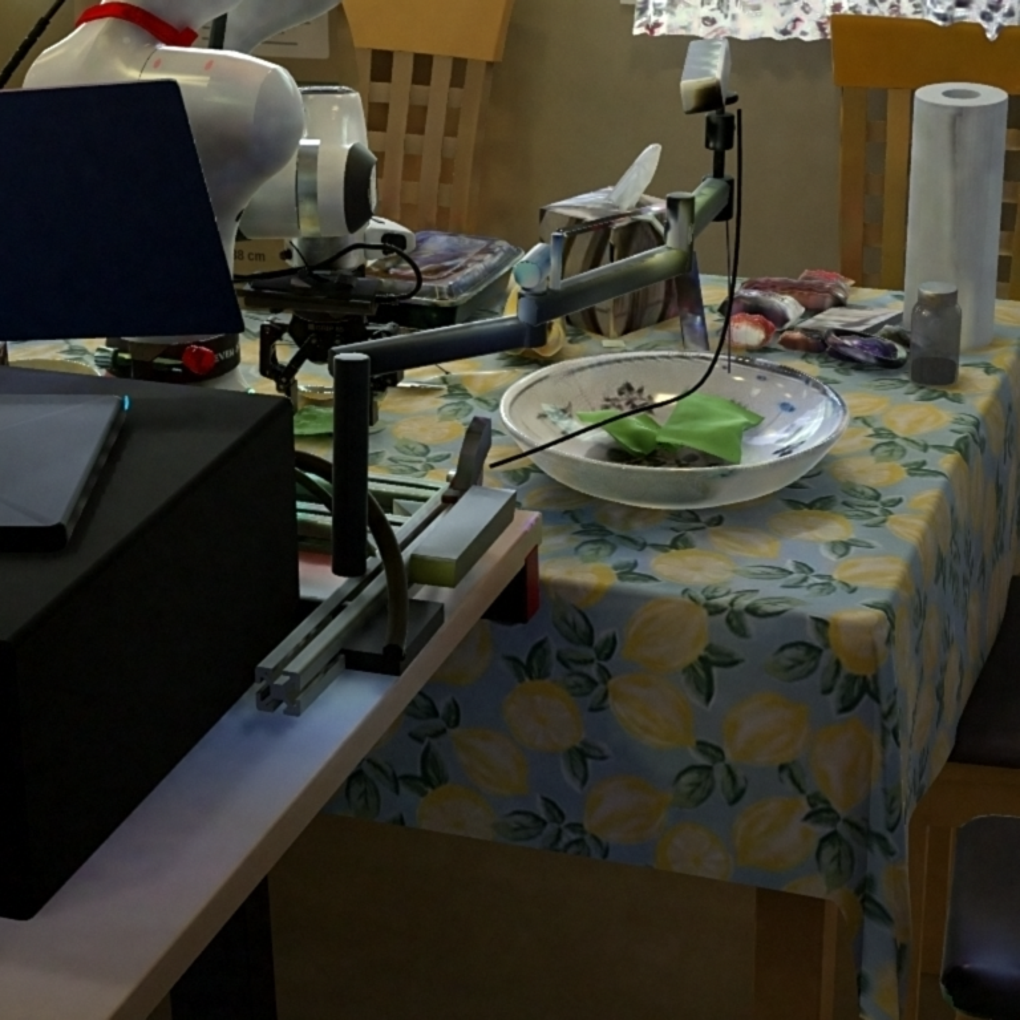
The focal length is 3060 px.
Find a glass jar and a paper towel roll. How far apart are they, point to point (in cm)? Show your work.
Glass jar: at (943, 352), depth ≈ 321.4 cm
Paper towel roll: at (970, 174), depth ≈ 326.0 cm
Gap across the image ≈ 19.5 cm
Depth gap = 326.0 − 321.4 = 4.6 cm
Distance = √(gap across the image² + depth gap²) = √(19.5² + 4.6²) = 20.0 cm
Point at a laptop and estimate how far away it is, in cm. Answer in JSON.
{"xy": [132, 191], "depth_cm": 237.8}
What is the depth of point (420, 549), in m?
2.555
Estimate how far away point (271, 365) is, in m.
3.149
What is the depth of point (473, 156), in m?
4.140
